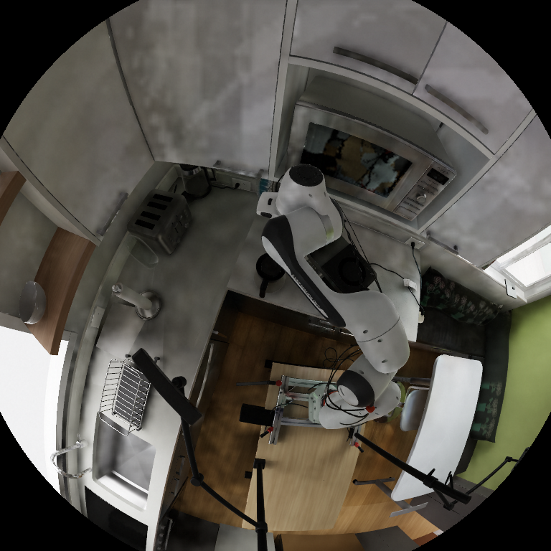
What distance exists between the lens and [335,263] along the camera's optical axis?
75.4 centimetres

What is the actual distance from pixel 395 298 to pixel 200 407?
4.639ft

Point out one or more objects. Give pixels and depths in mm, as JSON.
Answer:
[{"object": "toaster", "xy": [161, 229], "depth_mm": 909}, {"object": "dark floral cushion", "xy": [463, 311], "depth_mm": 1344}, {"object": "cabinet door", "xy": [504, 213], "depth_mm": 370}, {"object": "silver microwave", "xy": [404, 173], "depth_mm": 473}]

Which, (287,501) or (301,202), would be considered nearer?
(301,202)

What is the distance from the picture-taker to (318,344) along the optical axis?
1.870 metres

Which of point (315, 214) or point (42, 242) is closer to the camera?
point (315, 214)

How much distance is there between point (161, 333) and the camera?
930mm

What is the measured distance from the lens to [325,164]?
552 mm

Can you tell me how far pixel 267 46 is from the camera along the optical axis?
25.7 cm

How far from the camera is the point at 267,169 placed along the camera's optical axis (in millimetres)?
626

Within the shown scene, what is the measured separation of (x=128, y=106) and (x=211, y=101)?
0.315 meters

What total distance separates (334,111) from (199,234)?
952mm

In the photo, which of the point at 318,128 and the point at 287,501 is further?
the point at 287,501

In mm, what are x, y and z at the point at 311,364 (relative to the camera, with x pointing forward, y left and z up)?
(1803, -325, -810)

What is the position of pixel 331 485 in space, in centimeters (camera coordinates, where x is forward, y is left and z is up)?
(77.6, -32.7, -123.5)

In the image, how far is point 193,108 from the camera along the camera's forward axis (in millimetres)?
445

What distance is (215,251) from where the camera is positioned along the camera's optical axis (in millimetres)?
1105

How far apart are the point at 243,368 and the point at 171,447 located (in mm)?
1048
